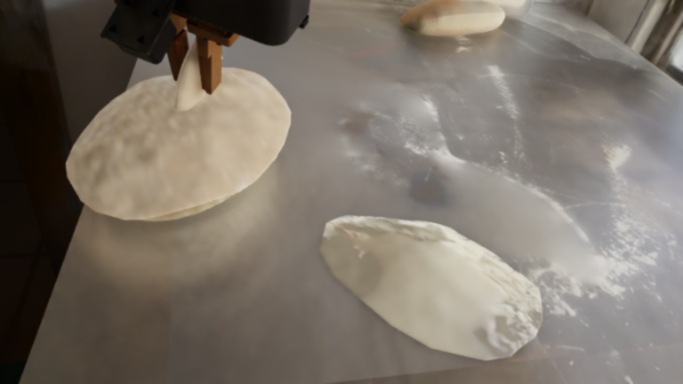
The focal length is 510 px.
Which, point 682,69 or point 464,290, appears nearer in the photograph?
point 464,290

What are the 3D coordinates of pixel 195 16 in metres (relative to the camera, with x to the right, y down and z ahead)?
(-0.078, -0.094, 0.272)

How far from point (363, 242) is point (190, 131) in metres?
0.13

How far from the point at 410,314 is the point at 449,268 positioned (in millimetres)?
42

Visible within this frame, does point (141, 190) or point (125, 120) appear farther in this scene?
point (125, 120)

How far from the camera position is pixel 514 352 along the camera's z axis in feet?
0.95

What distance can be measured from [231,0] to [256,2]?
1.4 centimetres

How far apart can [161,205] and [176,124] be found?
62 millimetres

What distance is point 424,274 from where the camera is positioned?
31.0cm

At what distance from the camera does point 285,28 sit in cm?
26.3

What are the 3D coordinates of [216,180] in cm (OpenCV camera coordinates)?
(-7.7, -0.7, 31.4)

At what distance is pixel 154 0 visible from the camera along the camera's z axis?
0.26 metres

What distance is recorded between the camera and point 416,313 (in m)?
0.30

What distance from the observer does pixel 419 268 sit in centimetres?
31.3

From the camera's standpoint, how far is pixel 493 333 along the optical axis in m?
0.29

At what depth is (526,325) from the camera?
11.98 inches

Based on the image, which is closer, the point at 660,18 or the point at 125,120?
the point at 125,120

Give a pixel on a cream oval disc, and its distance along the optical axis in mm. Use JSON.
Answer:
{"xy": [162, 132], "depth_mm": 320}
